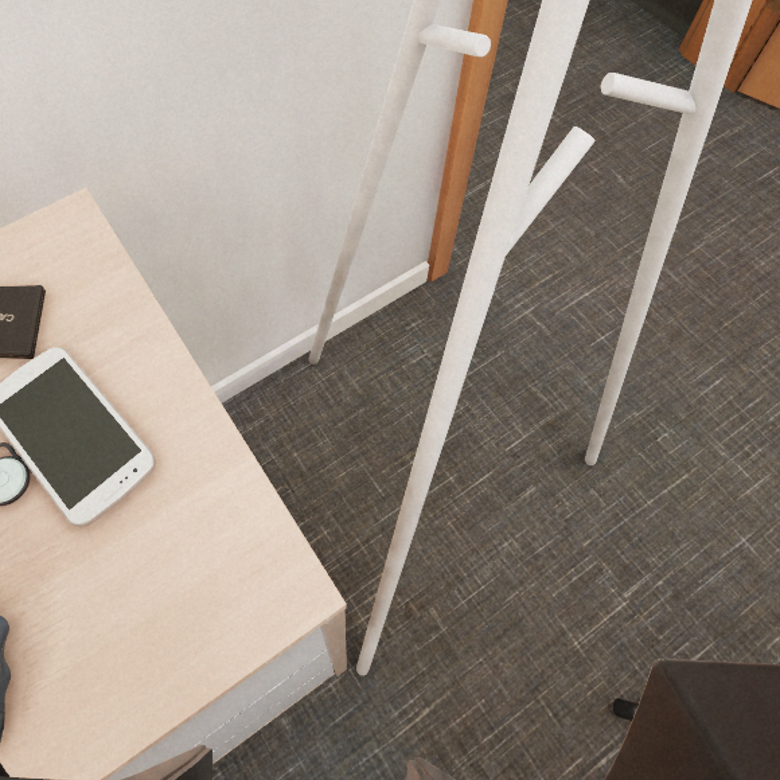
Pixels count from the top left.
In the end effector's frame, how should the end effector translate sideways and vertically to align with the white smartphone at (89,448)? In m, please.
It's 0.167 m to the left and 0.106 m down in the gripper's frame.
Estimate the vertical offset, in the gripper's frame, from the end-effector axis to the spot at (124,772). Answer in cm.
In the gripper's own frame, the vertical correction needed to align with the spot at (124,772) is 28.5 cm down.
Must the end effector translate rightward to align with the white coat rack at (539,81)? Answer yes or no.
Yes
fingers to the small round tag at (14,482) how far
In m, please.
Roughly 0.394 m.
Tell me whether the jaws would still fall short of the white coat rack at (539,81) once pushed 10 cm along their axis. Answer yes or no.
Yes
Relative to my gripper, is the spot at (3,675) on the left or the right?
For the spot at (3,675), it's left.
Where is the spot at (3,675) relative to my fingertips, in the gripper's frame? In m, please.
The hand-frame displacement from the fingertips to the spot at (3,675) is 0.188 m to the left, 0.194 m down and 0.215 m forward.
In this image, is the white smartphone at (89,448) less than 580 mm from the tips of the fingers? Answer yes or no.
Yes
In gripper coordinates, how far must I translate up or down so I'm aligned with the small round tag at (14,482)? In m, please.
The up/down move of the end effector in its own frame that lines it up with the small round tag at (14,482) is 0.123 m down.
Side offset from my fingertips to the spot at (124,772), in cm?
Maybe 13.1 cm to the left.
